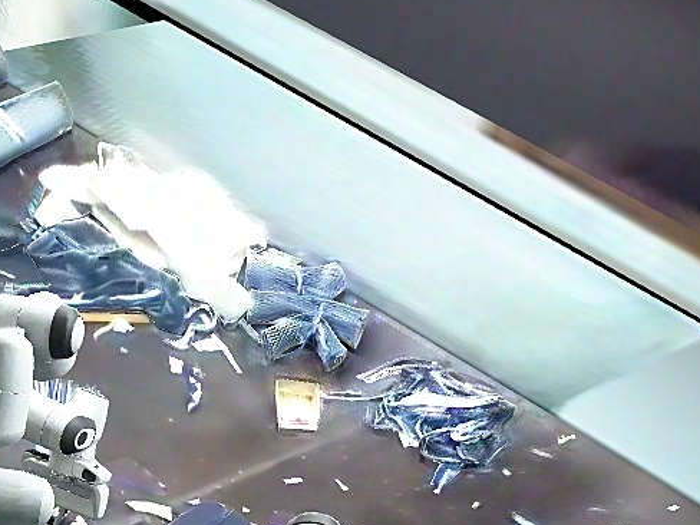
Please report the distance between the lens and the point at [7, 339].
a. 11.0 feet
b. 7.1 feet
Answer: a.
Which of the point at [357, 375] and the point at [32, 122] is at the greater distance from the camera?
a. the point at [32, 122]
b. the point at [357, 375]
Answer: a.
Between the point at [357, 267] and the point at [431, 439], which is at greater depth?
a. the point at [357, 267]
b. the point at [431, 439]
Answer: a.
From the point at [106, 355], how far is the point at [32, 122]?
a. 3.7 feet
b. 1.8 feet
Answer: a.
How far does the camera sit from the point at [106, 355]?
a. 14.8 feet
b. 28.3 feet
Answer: a.
